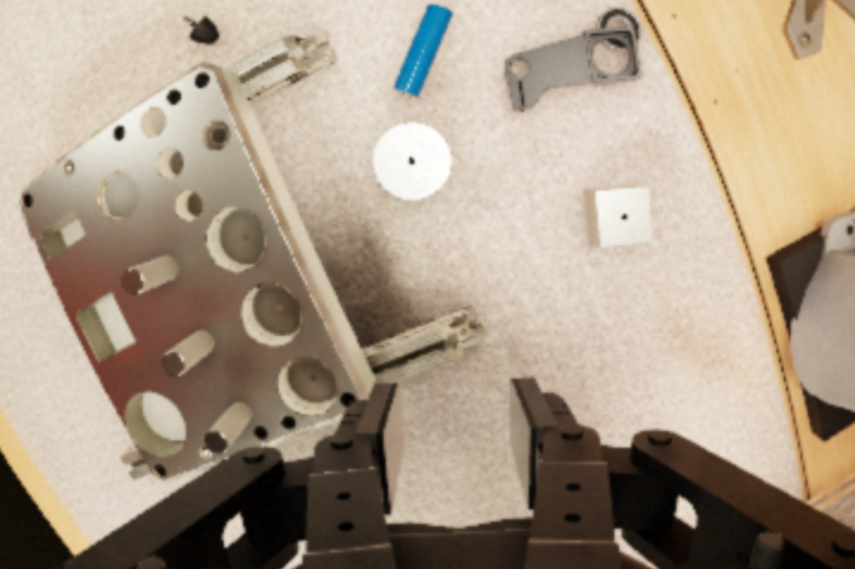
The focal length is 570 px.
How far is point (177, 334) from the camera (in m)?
0.343
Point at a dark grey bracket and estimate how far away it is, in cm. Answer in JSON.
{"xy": [575, 58], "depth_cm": 33.0}
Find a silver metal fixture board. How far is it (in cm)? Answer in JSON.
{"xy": [184, 241], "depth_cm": 32.6}
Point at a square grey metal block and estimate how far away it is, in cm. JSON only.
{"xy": [622, 208], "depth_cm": 34.3}
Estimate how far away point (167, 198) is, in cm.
31.8
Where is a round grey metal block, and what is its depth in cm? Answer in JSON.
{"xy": [417, 151], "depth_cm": 33.9}
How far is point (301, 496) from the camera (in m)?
0.113
